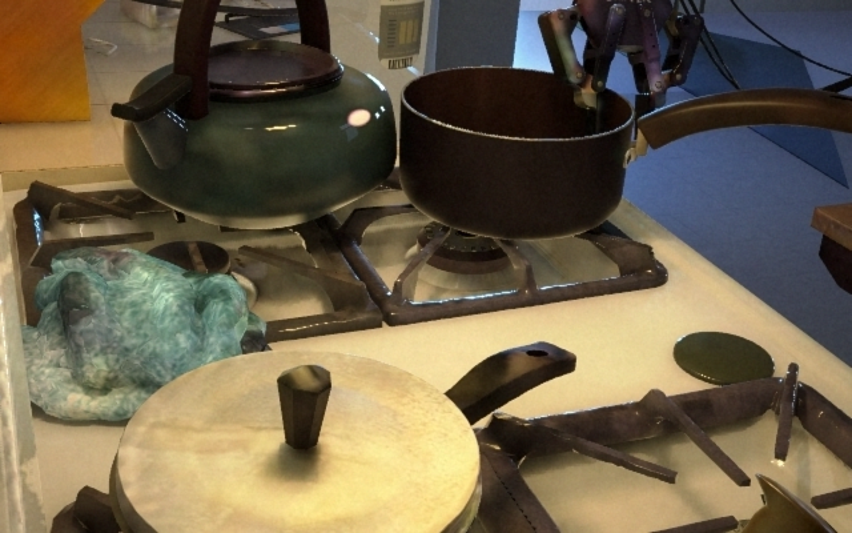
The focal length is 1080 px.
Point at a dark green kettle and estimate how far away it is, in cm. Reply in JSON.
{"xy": [306, 164], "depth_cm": 76.1}
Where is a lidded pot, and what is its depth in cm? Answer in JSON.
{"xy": [487, 395], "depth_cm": 53.1}
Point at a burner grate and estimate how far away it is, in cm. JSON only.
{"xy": [503, 452], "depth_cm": 60.4}
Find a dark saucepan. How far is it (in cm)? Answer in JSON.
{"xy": [483, 163], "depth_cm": 77.5}
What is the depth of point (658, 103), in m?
0.874
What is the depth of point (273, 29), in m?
1.403
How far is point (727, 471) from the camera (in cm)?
57.3
